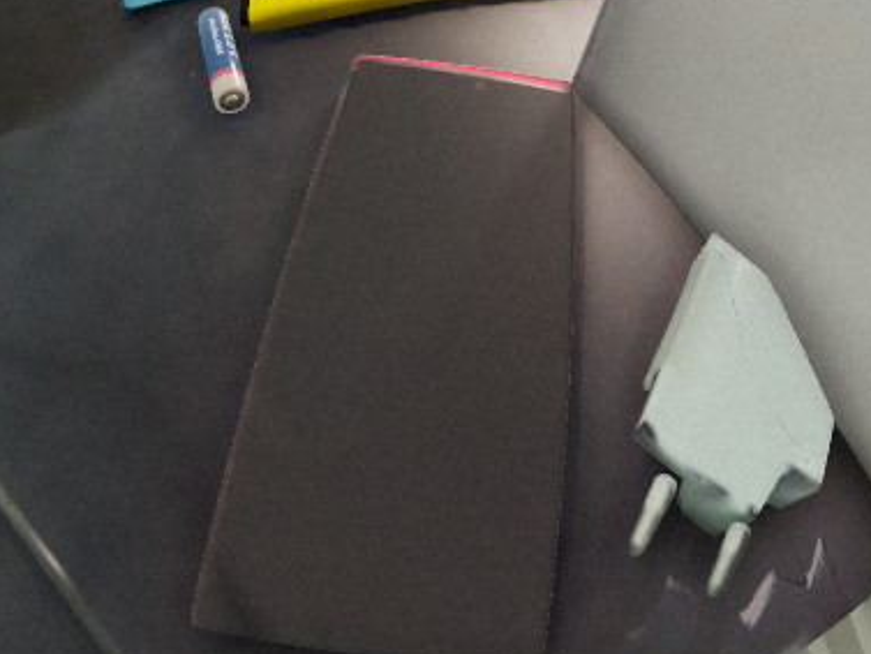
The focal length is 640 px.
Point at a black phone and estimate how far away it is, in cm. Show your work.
Location: (421, 435)
Edge pixels: (261, 341), (570, 379)
Span in pixels = sqrt((570 - 261)**2 + (379 - 341)**2) = 311 px
Actual span ~ 6.3 cm
Distance = focal length * actual span / span in pixels = 640 * 6.3 / 311 = 13.0 cm
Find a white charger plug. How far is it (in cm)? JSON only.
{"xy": [754, 417], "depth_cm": 11.3}
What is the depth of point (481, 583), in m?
0.106
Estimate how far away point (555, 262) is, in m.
0.139
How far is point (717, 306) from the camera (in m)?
0.125
